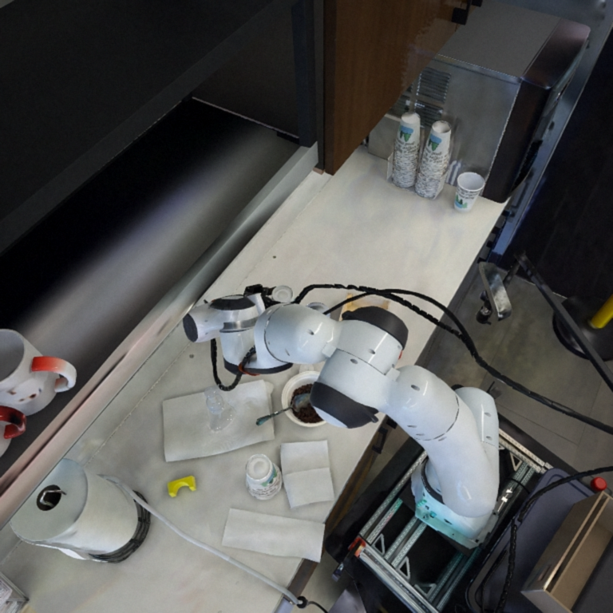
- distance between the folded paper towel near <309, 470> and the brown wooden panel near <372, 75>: 3.0 feet.
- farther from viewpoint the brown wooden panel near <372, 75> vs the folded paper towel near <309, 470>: The folded paper towel.
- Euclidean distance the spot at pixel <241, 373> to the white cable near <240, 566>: 1.4 feet.
